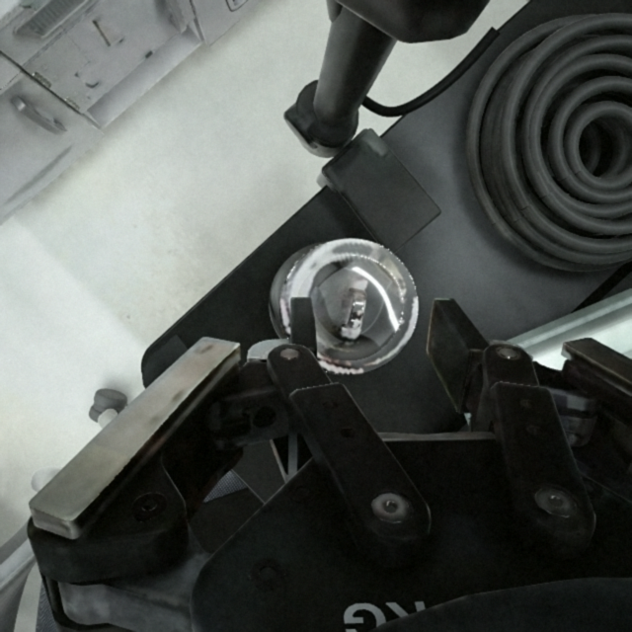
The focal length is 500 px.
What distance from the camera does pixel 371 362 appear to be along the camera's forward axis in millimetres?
197

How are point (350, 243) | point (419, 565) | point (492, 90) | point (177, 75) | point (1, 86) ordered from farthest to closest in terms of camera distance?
point (177, 75) > point (1, 86) > point (492, 90) > point (350, 243) > point (419, 565)

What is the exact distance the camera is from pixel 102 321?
1.021 m

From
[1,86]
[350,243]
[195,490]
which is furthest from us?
[1,86]

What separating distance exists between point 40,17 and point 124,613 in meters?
0.685

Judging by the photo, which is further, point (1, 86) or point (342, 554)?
point (1, 86)

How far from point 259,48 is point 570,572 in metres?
1.088

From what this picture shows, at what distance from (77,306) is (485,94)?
3.143 ft

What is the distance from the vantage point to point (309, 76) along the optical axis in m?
1.002

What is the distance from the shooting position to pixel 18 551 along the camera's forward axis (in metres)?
0.293

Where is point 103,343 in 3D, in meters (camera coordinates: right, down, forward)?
(-0.435, 0.056, 1.025)

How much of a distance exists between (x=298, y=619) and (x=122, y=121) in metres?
1.082

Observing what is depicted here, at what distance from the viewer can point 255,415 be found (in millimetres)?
123

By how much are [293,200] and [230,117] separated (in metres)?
0.206

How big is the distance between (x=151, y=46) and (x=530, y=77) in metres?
0.713

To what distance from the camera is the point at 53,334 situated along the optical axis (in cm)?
101.8

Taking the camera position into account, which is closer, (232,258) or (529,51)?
(529,51)

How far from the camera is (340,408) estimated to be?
99mm

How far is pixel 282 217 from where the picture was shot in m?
1.024

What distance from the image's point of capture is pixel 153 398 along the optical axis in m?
0.100

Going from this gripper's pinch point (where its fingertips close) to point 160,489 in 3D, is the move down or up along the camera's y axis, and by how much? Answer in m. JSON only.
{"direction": "down", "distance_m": 0.027}

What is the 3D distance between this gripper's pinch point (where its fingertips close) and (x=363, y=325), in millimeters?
18

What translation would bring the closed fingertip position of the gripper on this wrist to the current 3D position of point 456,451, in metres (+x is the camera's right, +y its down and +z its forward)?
(0.008, 0.024, -0.078)

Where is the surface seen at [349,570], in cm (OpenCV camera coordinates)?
(0.5, 3.7, 7.4)

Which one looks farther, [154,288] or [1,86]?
[154,288]

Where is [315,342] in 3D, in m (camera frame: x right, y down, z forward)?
(0.000, 0.007, 0.138)

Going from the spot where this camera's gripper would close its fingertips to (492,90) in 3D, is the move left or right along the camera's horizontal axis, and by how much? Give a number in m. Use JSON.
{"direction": "right", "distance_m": 0.071}
